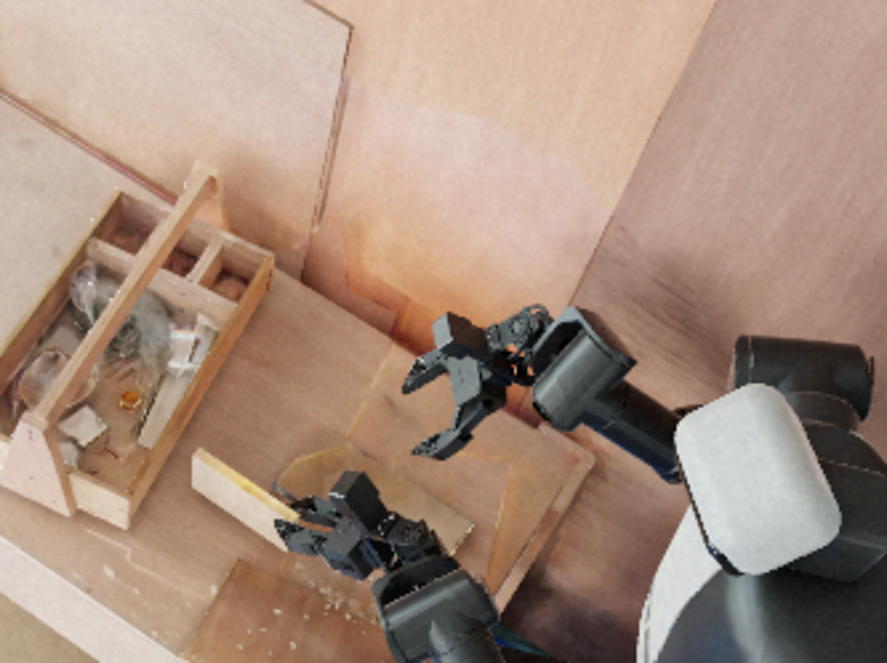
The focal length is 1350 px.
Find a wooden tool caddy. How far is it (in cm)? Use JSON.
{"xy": [30, 459], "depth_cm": 176.1}
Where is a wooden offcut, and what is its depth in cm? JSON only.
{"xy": [259, 507], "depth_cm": 180.1}
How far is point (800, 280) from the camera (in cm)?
161.9
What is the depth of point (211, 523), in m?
1.89
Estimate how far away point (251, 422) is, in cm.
198.8
